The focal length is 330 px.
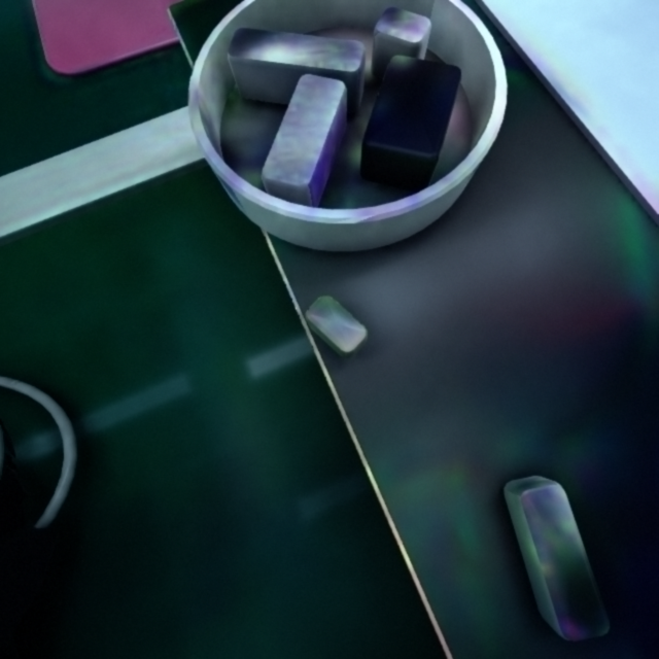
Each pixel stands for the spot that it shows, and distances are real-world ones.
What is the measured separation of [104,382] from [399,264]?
15.5cm

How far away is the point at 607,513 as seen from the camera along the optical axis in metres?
0.09

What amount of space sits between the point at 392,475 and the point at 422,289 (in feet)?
0.18

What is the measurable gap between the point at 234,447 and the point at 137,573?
0.215 feet

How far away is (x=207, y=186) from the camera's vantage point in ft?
0.62

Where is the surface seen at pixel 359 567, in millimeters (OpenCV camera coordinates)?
(13, 102, 142)

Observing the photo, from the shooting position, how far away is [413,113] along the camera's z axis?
9.2cm

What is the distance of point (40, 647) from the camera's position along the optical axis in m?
0.14

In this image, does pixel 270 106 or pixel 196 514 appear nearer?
pixel 270 106

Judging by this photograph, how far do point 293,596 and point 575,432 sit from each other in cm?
12.8

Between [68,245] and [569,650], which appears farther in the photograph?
[68,245]

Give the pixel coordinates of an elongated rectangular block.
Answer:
(323, 114)

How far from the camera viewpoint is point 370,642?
13.5 cm

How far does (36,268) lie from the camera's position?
0.18 m

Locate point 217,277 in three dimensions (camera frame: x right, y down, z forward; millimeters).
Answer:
(-59, -28, 177)

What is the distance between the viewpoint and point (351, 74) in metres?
0.10

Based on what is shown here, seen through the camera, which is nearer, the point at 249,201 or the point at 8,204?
the point at 249,201

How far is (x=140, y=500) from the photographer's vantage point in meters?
0.15
